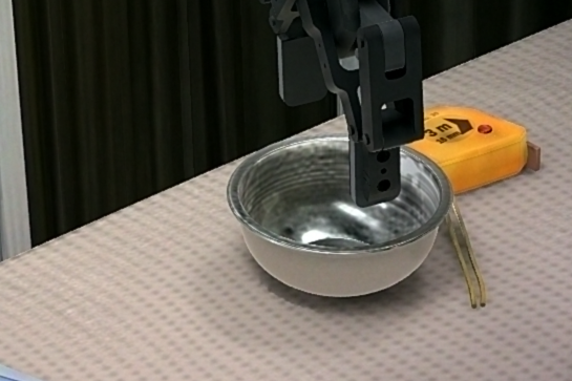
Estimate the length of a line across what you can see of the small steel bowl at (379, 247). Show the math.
Actual span: about 12.8 cm
Edge pixels: (226, 192), (436, 235)
Apparent span = sqrt((436 - 226)^2 + (235 - 192)^2) = 214 px
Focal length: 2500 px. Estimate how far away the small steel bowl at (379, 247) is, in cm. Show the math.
Depth = focal length * actual span / apparent span = 2500 * 12.8 / 214 = 149.5 cm
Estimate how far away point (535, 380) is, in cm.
142.5
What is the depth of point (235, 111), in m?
2.13
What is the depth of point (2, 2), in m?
1.71
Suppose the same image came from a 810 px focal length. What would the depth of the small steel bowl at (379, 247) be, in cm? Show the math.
Depth = focal length * actual span / apparent span = 810 * 12.8 / 214 = 48.4 cm
